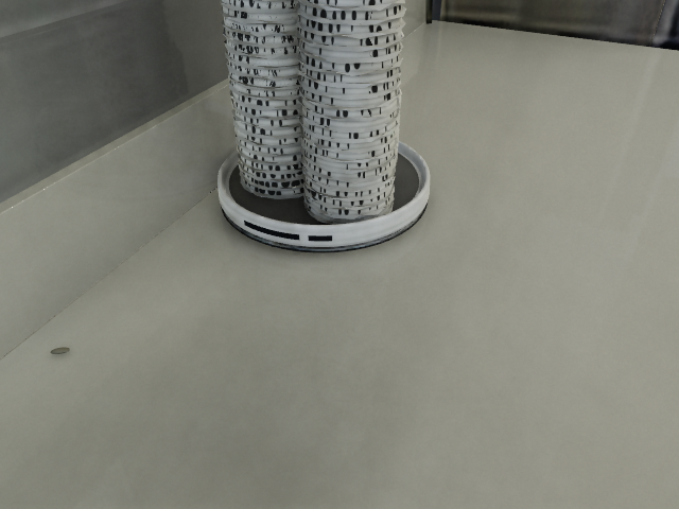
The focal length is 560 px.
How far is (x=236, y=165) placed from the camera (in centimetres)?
62.4

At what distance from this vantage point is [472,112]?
801mm

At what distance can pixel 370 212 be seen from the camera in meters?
0.520

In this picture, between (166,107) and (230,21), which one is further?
(166,107)

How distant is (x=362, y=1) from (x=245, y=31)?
0.381ft

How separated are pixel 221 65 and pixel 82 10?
0.185 metres

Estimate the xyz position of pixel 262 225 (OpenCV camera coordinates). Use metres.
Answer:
(-0.071, -0.027, 0.522)

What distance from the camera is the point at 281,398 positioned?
0.389 m

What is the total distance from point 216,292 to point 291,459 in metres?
0.178

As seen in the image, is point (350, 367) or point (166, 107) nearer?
point (350, 367)

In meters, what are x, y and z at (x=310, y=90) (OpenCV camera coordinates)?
(-0.024, -0.135, 0.460)

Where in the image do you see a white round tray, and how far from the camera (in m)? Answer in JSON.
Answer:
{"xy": [277, 223], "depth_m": 0.514}

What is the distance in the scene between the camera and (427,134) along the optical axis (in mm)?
741

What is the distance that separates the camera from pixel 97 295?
47.8cm

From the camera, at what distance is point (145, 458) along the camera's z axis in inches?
13.87

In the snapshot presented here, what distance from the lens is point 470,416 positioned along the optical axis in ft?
1.230

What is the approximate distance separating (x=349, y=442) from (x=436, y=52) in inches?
33.65

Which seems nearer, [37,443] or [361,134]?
[37,443]
